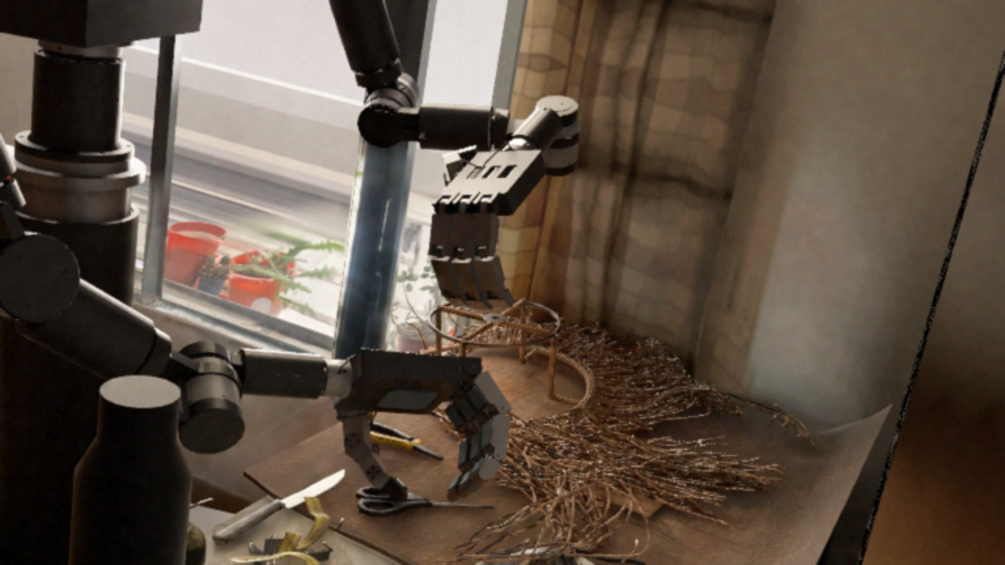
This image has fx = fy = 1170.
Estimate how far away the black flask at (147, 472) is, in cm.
86.0
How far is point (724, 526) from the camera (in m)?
1.456
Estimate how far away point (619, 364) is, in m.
1.811
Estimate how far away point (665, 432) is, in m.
1.701
